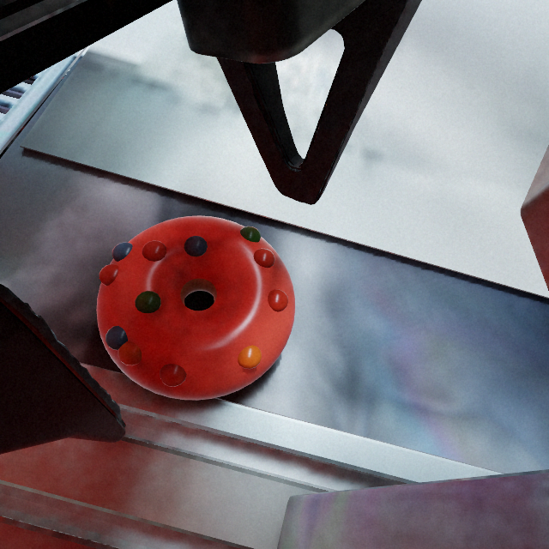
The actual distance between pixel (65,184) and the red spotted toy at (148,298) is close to 84 millimetres.
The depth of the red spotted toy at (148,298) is 136 millimetres.
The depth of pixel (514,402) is 162 millimetres.
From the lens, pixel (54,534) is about 129 millimetres away.
